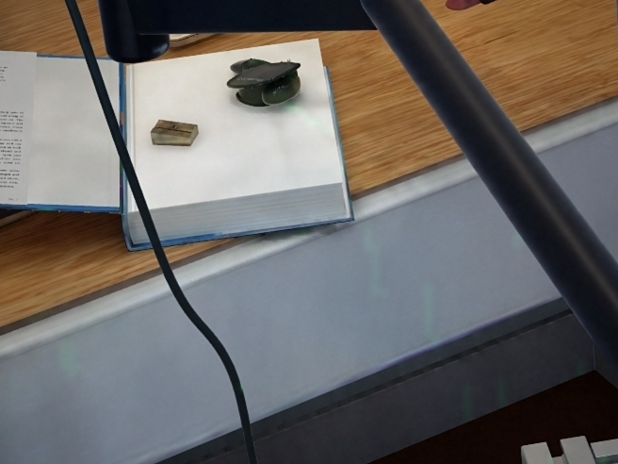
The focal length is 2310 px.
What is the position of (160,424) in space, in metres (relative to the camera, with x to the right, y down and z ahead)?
(-0.105, 0.136, 1.630)

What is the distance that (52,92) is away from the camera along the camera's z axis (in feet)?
5.703

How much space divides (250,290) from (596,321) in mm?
950

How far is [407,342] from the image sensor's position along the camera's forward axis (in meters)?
1.707

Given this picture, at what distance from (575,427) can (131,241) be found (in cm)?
108.6

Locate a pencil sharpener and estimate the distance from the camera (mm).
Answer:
(168, 128), 1682 mm

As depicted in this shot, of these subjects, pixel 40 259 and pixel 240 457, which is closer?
pixel 40 259

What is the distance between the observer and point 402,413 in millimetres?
2581

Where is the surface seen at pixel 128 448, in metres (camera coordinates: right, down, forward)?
(-0.127, 0.152, 1.625)

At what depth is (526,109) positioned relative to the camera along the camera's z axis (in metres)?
1.723

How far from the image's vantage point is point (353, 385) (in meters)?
2.546

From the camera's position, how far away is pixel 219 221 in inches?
63.51

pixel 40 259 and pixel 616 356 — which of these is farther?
pixel 40 259

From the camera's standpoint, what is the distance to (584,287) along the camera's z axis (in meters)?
0.688

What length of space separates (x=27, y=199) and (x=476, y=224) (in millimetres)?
330

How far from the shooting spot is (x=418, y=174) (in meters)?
1.669

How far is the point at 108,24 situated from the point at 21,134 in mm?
641

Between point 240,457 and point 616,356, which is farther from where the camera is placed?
point 240,457
